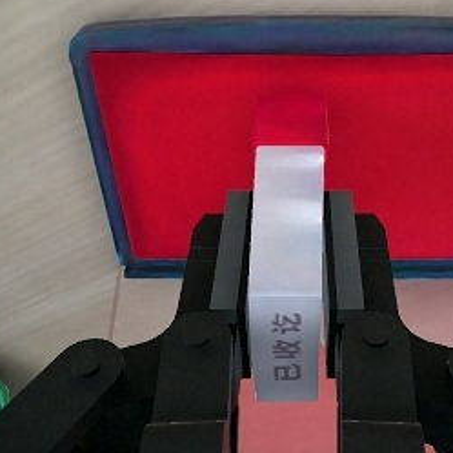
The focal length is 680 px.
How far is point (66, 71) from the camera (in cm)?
17.4
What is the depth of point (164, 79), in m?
0.167
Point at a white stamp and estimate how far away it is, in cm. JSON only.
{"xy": [286, 341], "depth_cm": 12.9}
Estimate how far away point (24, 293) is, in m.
0.228
